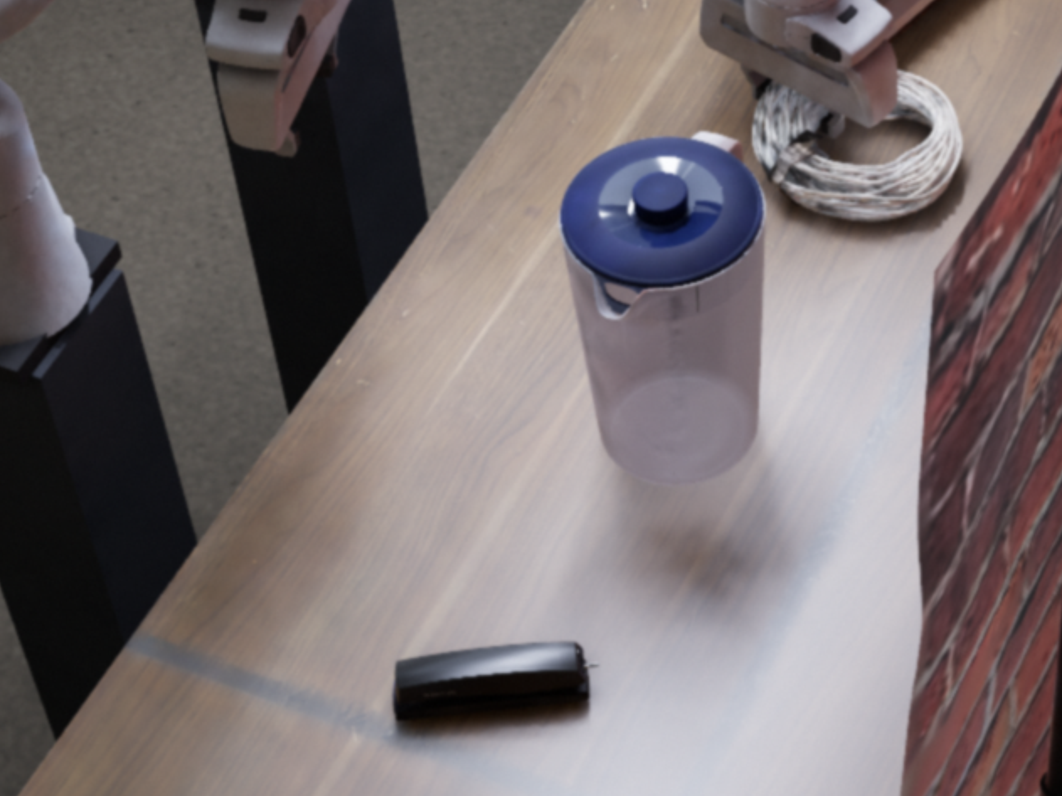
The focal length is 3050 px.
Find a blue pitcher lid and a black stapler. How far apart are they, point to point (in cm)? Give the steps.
Blue pitcher lid: at (635, 216), depth ≈ 237.1 cm
Black stapler: at (477, 690), depth ≈ 238.6 cm
Difference in the image plane ≈ 39.0 cm
Depth difference = 238.6 - 237.1 = 1.5 cm
Distance = √(difference in the image plane² + depth difference²) = √(39.0² + 1.5²) = 39.0 cm
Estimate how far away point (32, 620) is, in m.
3.028
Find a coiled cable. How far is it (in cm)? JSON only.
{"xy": [941, 157], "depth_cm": 271.0}
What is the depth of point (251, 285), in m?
3.939
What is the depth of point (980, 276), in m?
1.538
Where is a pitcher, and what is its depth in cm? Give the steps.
Location: (704, 369)
Opposite edges: (584, 355), (762, 330)
Size in pixels = √((762 - 584)² + (355 - 330)²) = 180 px
Physical size ≈ 14.4 cm
Distance = focal length · physical size / size in pixels = 3050 · 14.4 / 180 = 244.0 cm
